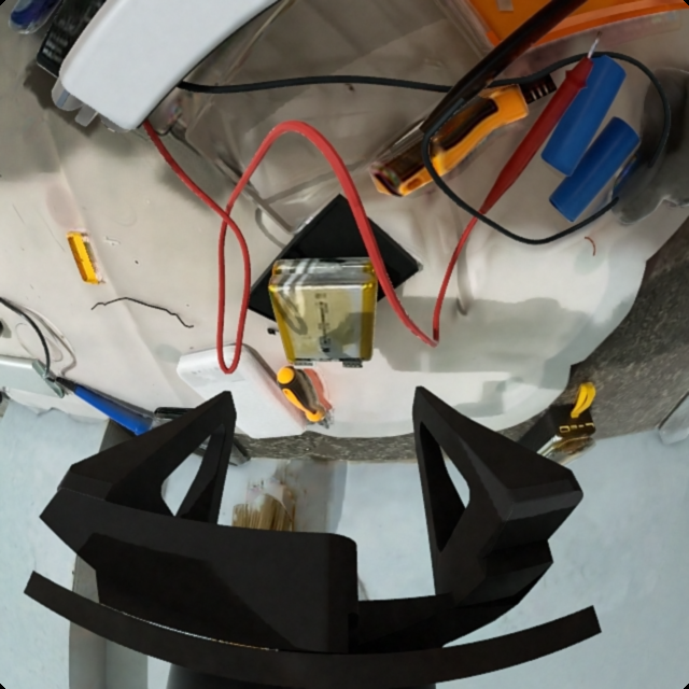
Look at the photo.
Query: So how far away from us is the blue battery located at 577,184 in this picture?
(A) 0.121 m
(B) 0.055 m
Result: (A) 0.121 m
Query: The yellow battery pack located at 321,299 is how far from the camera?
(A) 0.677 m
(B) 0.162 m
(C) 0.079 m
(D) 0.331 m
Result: (B) 0.162 m
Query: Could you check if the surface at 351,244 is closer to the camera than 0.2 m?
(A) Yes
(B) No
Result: (A) Yes
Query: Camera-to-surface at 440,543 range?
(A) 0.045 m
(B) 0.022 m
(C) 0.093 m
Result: (C) 0.093 m
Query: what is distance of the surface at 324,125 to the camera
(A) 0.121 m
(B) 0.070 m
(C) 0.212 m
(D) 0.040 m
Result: (A) 0.121 m
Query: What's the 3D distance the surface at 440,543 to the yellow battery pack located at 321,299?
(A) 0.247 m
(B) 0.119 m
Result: (B) 0.119 m
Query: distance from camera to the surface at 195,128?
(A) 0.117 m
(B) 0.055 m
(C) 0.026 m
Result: (A) 0.117 m
